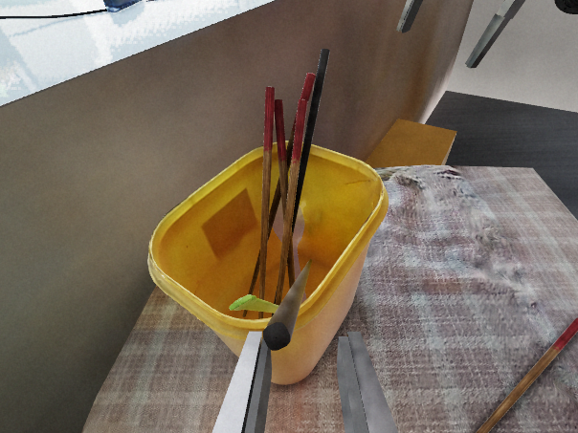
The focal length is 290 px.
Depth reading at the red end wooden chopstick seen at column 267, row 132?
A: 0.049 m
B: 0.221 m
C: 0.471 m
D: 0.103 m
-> B
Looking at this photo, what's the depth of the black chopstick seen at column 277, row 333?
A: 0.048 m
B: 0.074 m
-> B
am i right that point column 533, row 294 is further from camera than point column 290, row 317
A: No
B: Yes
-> B
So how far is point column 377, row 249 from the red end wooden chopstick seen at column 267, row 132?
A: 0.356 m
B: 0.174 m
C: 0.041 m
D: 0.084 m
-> B
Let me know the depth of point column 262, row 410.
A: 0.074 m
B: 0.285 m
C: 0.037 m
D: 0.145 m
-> A
